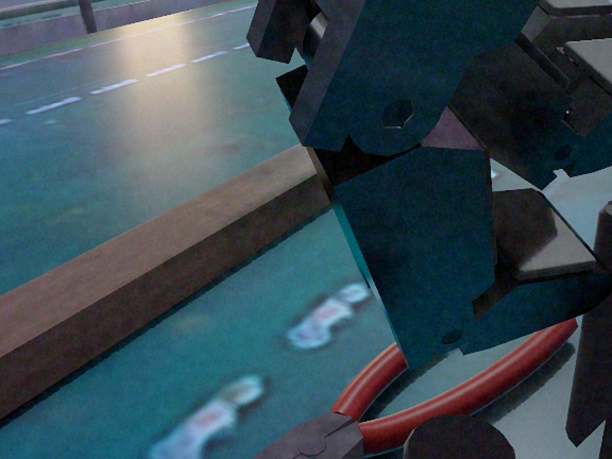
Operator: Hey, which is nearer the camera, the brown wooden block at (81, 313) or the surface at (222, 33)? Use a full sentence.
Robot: Between the surface at (222, 33) and the brown wooden block at (81, 313), the nearer to the camera turns out to be the brown wooden block at (81, 313).
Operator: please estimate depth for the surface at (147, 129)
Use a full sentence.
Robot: The surface at (147, 129) lies at roughly 54.5 cm from the camera.
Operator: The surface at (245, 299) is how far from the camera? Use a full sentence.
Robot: The surface at (245, 299) lies at roughly 29.1 cm from the camera.
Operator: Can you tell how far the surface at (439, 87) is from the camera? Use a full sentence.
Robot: The surface at (439, 87) has a depth from the camera of 8.7 cm.
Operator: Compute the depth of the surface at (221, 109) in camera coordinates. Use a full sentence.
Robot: As far as I can tell, the surface at (221, 109) is 57.8 cm from the camera.
